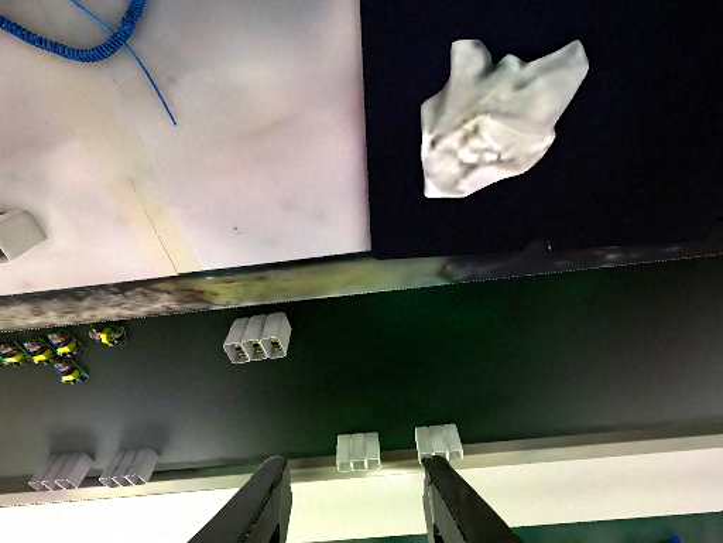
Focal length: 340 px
Between the blue coiled cord near [129, 23] and the green circuit board near [74, 374], the greater distance from the camera belongs to the green circuit board.
The z-distance from the camera to the spot at pixel [318, 198] is 13.7 inches.
Going straight from the grey conveyor rail near [359, 277] to the white rag near [477, 108] covers 8.4 inches.
Behind the white rag near [477, 108], at a greater camera distance, sits the filled case near [235, 333], by 5.5 inches.
Of the two, the spot at pixel [631, 137] and the spot at pixel [507, 494], the one nearest the camera is the spot at pixel [631, 137].
